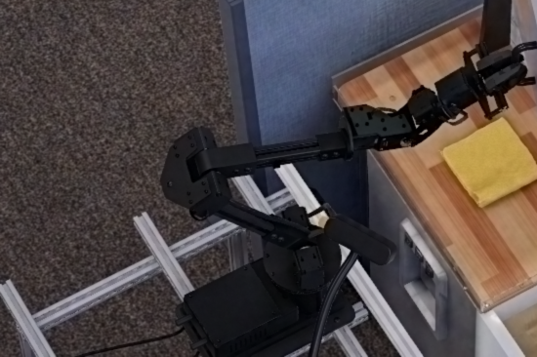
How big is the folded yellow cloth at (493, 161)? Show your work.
True span ≈ 10.3 cm
Endpoints: (458, 180), (525, 145)
Span in pixels = √((525 - 458)² + (180 - 145)²) = 76 px
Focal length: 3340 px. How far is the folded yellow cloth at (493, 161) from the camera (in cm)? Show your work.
Depth = focal length × true span / span in pixels = 3340 × 10.3 / 76 = 452.7 cm
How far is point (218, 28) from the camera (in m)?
5.17
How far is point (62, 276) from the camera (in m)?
4.92
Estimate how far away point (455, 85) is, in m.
4.01
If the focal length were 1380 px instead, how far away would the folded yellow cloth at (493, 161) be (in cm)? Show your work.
Depth = focal length × true span / span in pixels = 1380 × 10.3 / 76 = 187.0 cm
